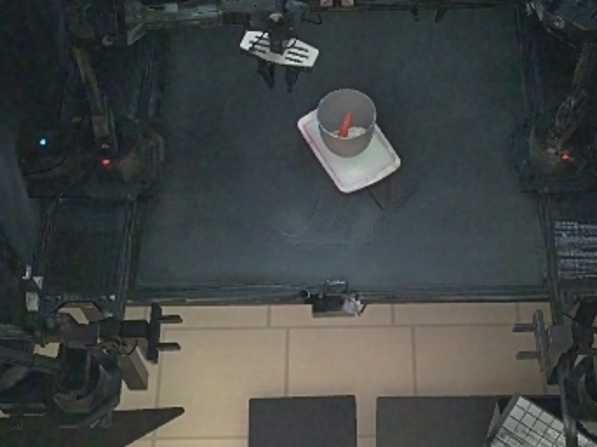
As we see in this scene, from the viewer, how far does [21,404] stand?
1916 millimetres

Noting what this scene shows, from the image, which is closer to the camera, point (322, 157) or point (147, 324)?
point (147, 324)

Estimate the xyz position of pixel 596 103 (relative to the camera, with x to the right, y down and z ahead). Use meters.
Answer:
(0.654, -0.264, 2.223)

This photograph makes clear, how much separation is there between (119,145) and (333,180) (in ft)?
1.469

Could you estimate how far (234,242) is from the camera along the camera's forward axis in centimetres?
210.9

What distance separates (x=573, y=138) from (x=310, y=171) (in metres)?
0.551

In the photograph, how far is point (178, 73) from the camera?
7.653 feet

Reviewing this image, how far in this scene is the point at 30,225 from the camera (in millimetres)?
2101

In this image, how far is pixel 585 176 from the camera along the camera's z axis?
6.881ft

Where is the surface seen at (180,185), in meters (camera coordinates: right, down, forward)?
(-0.251, -0.081, 2.186)

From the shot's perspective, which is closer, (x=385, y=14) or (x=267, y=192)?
(x=267, y=192)

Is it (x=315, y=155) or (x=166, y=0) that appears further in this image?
(x=166, y=0)

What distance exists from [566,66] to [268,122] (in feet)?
2.230

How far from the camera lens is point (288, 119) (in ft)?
7.393

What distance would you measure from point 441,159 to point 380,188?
150 mm

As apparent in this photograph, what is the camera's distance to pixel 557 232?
207.1 centimetres

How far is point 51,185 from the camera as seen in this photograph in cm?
217.5
